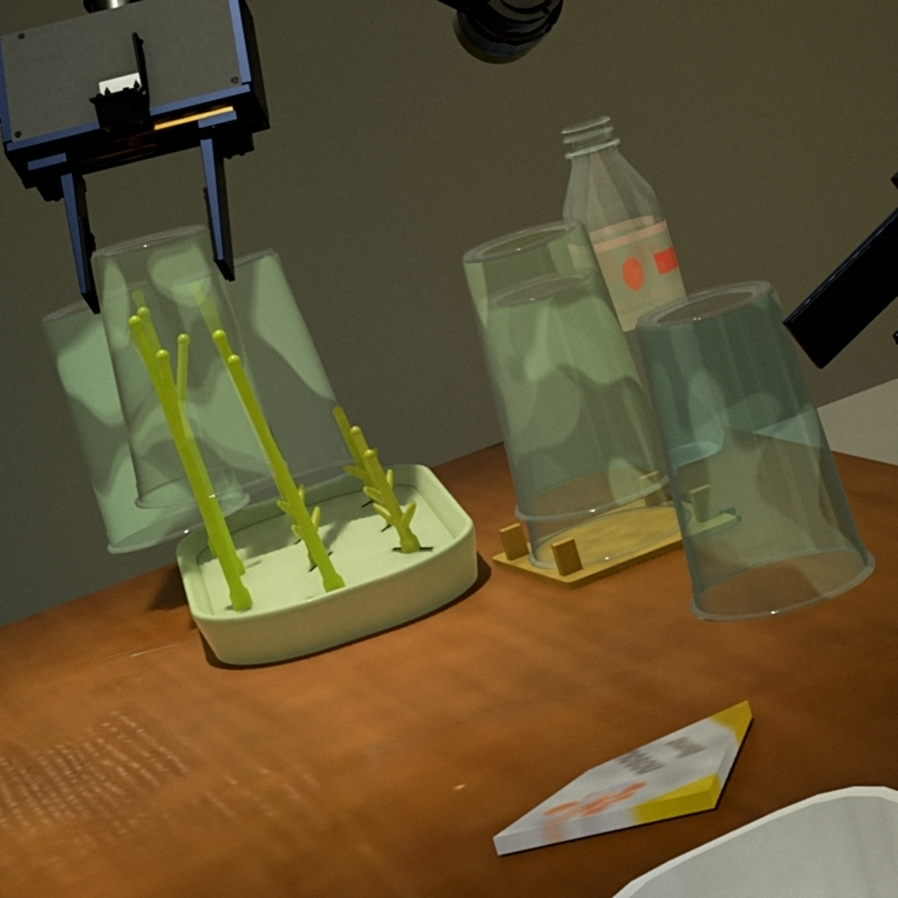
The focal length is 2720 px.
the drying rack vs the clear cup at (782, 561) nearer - The clear cup
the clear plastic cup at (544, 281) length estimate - 0.5 feet
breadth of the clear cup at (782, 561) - 0.3 feet
